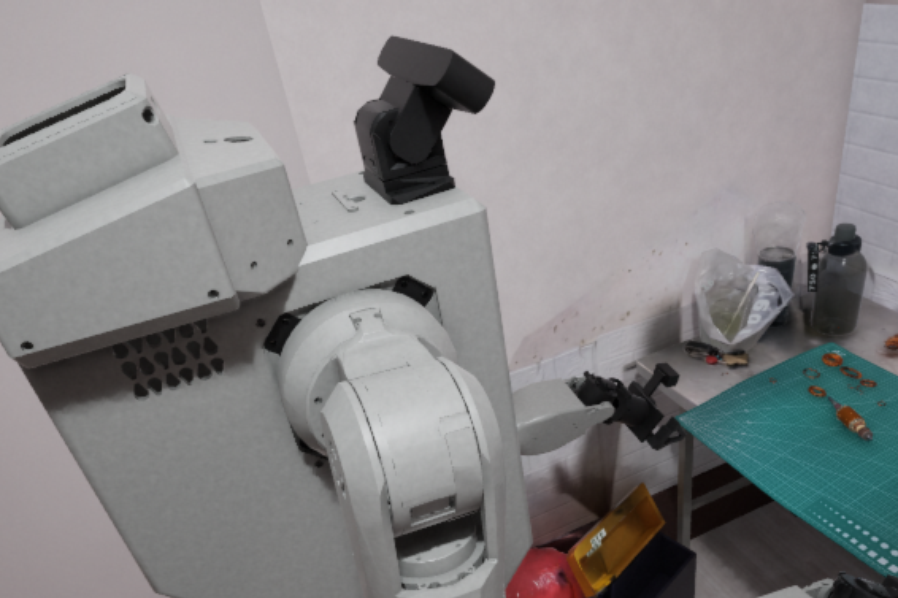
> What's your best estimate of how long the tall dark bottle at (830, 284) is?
It comes to about 0.25 m.
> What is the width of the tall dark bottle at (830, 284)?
It's about 0.14 m across.
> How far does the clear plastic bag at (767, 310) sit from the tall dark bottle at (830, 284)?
My estimate is 0.16 m.
